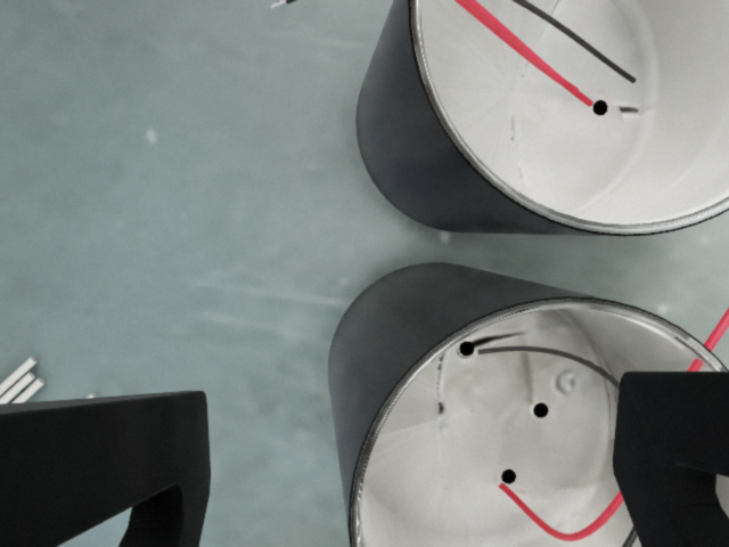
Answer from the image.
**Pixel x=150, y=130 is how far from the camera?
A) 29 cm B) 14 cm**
A)

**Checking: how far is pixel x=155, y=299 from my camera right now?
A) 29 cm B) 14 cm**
A)

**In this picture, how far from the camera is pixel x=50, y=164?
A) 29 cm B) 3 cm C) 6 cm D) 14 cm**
A)

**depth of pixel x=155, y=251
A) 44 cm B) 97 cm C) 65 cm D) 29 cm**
D)

